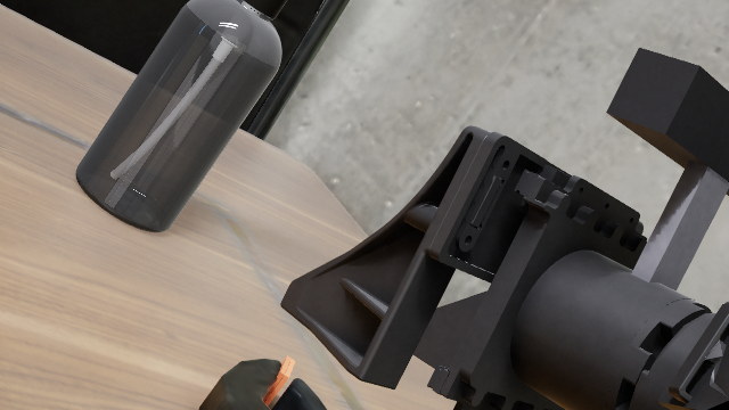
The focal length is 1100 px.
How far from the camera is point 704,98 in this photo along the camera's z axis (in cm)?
36.8

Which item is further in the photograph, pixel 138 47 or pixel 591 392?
pixel 138 47

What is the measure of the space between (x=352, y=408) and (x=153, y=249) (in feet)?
0.50

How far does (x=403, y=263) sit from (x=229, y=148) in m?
0.60

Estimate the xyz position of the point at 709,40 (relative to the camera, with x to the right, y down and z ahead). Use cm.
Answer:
(26.6, -12.7, 84.9)

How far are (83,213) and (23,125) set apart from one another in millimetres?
102

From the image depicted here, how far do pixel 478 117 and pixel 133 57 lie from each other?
0.33 m

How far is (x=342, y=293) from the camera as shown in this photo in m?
0.44

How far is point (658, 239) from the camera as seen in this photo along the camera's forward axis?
0.39m

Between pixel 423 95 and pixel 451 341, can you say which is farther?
pixel 423 95

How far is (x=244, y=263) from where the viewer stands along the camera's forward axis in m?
0.74

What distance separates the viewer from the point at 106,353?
50.8 centimetres

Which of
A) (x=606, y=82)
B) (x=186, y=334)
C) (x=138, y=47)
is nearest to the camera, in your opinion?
(x=186, y=334)

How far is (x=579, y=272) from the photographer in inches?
15.53

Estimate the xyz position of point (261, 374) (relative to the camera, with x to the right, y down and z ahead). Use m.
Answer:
(-0.050, 0.083, 0.537)

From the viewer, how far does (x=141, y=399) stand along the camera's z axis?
19.36 inches

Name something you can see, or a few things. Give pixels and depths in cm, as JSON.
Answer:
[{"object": "soap dispenser", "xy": [216, 44], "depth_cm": 63.7}]

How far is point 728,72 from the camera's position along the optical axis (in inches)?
32.48
